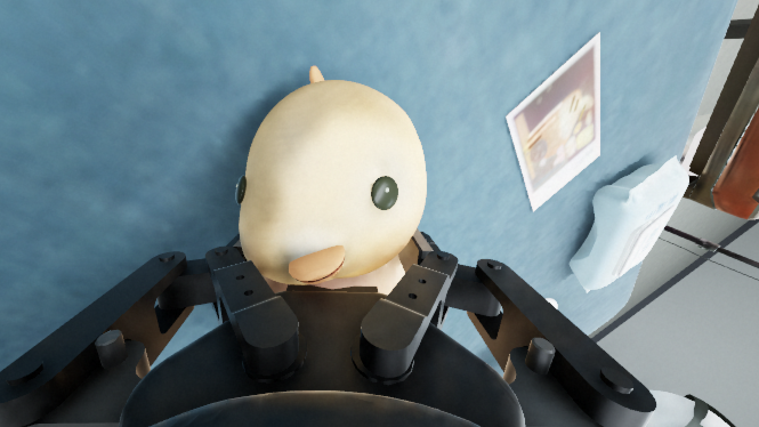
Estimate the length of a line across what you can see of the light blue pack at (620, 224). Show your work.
True size ≈ 18.4 cm
Edge pixels: (583, 286), (658, 163)
Size in the image = sqrt((658 - 583)^2 + (286 - 163)^2) = 144 px
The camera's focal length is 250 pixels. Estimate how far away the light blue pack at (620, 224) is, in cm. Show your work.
Depth = focal length * true size / size in the image = 250 * 18.4 / 144 = 31.9 cm
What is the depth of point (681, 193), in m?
0.298
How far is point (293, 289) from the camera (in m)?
0.086
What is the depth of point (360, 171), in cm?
9.3
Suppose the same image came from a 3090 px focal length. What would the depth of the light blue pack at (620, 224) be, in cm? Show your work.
Depth = focal length * true size / size in the image = 3090 * 18.4 / 144 = 394.8 cm
